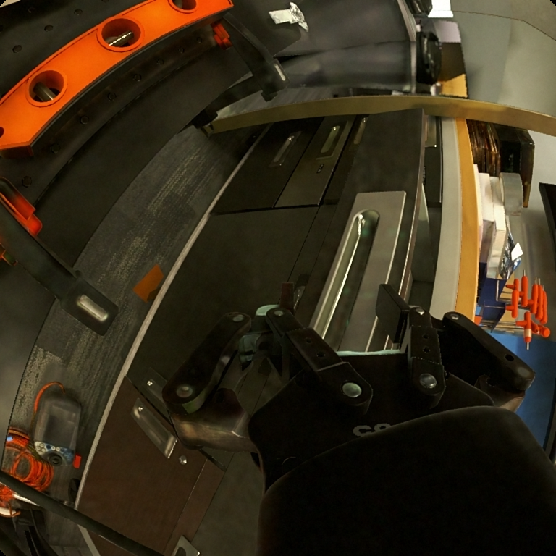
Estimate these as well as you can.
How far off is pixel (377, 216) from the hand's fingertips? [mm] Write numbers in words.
one hundred twelve millimetres
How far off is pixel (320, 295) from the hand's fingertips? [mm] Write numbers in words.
fifty-six millimetres
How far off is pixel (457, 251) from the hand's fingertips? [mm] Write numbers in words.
three hundred twenty-nine millimetres
